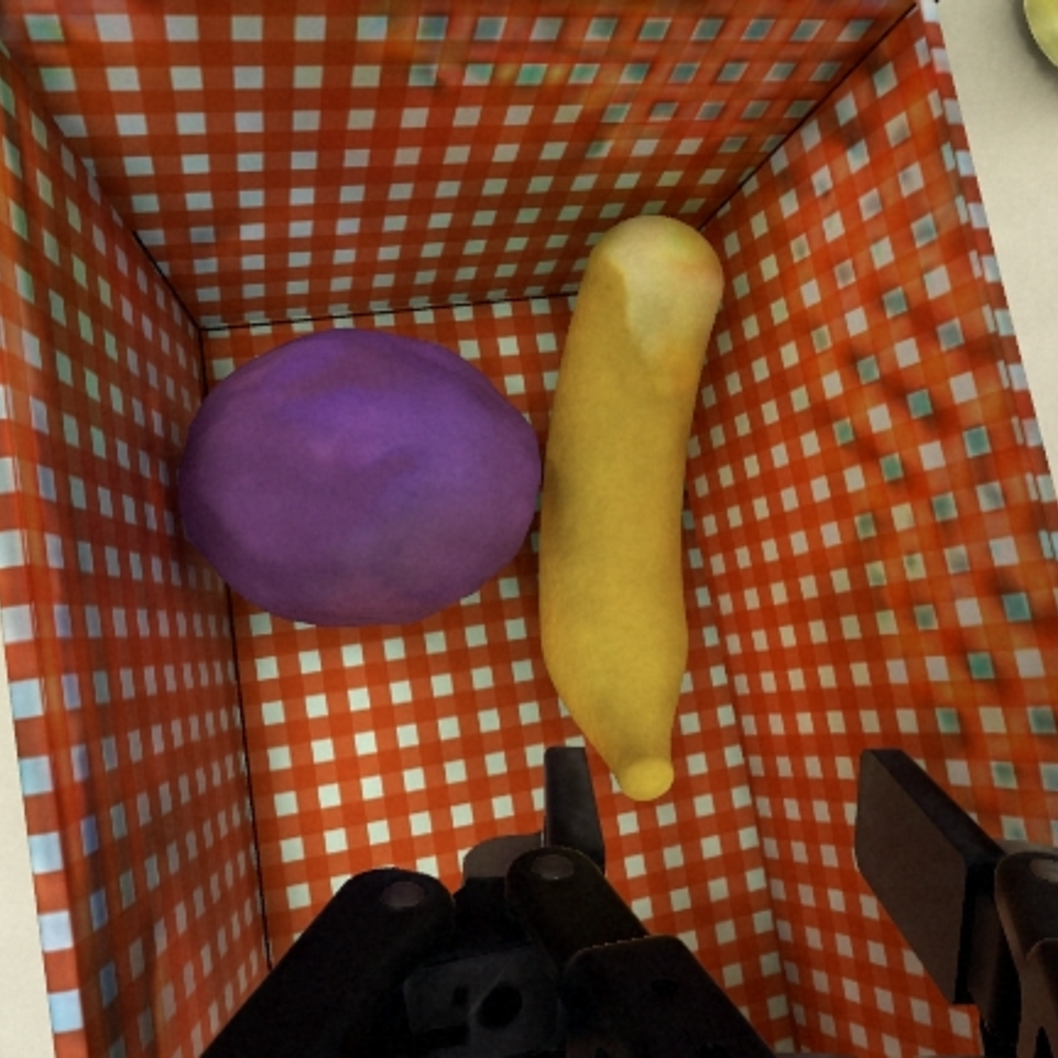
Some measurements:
[INFO] true width of the toy banana at column 606, row 679: 0.034 m
[INFO] the toy banana at column 606, row 679 size along longest axis: 0.120 m
[INFO] the purple toy at column 393, row 437 width estimate: 0.075 m
